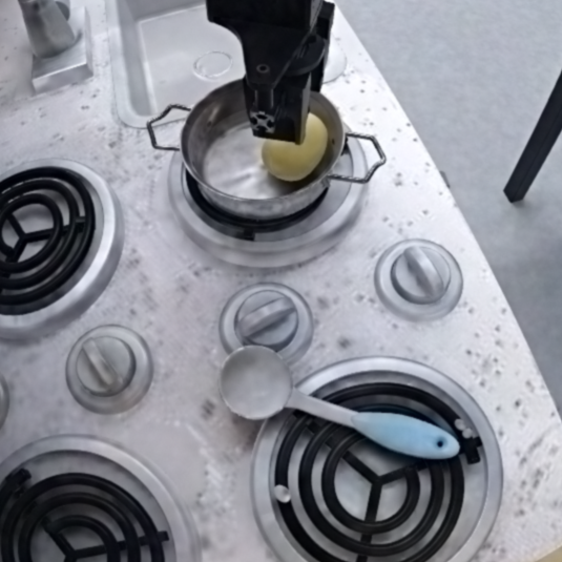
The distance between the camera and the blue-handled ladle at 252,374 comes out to 0.273 meters.
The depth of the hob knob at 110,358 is 0.287 meters.
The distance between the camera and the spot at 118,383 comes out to 0.278 meters.
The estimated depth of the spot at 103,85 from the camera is 0.395 meters.
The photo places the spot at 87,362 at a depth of 0.286 meters.
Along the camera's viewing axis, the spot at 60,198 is 0.341 meters out.
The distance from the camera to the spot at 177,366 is 0.296 meters.
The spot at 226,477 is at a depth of 0.269 meters.
